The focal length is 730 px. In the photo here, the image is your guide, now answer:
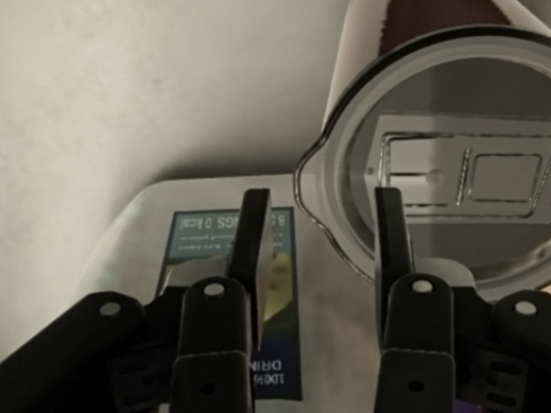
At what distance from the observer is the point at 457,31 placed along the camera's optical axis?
0.176m

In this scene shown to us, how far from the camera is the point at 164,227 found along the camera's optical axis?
0.319 meters

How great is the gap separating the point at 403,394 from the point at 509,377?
0.108ft

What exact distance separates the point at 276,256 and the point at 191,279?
0.138 meters

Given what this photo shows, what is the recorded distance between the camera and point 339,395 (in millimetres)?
235

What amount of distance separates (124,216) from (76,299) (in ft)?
0.174

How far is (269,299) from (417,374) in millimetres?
155

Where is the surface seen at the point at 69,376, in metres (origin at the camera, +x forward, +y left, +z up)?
(0.127, 0.034, -0.029)

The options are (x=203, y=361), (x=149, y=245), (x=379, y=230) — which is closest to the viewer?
(x=203, y=361)

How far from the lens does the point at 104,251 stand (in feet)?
1.081

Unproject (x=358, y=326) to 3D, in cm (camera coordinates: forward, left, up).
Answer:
(27.2, -3.1, -4.5)

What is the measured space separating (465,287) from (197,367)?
0.191 feet

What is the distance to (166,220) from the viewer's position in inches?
12.77

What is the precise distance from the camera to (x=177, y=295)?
0.148 m

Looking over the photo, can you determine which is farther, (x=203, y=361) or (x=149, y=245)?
(x=149, y=245)

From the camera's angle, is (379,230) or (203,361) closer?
(203,361)

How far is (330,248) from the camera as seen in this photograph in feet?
0.989

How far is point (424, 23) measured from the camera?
0.190 metres

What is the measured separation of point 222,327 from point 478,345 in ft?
0.154

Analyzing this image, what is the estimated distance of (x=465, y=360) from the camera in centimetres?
13.4

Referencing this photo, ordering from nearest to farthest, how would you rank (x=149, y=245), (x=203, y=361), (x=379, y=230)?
(x=203, y=361)
(x=379, y=230)
(x=149, y=245)

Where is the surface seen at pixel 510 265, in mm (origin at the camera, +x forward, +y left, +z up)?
(218, -72, -18)
